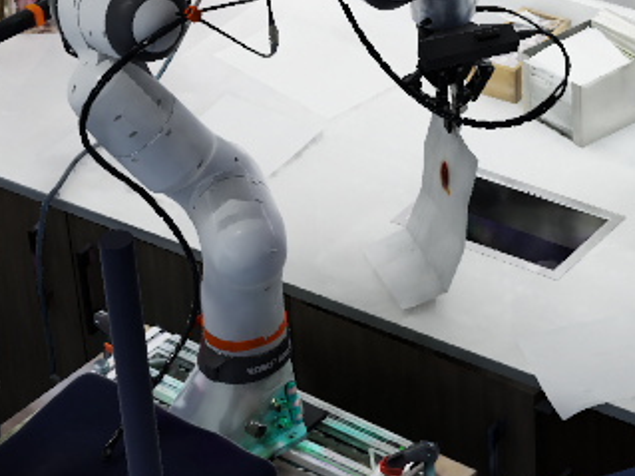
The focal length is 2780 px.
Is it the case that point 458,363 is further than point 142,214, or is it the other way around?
point 142,214

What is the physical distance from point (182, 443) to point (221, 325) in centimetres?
17.9

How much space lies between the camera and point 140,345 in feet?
9.996

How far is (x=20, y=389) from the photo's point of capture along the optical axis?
4.524 meters

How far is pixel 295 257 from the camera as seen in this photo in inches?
158.17

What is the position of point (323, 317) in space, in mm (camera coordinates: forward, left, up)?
(3971, -9, -114)

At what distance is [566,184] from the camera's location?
13.555 ft

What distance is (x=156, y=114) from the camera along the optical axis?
3477 mm

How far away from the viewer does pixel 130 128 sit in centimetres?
346.7

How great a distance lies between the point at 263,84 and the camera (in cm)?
442.2

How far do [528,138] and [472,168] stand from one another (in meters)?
0.448

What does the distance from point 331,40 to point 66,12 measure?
1.097m

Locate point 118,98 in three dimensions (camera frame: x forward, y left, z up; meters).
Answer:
(3.449, 0.246, 0.172)

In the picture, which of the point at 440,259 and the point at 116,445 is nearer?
the point at 116,445

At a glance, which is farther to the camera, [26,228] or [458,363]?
[26,228]

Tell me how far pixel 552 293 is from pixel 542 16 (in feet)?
2.227

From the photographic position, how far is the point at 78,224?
4.213m
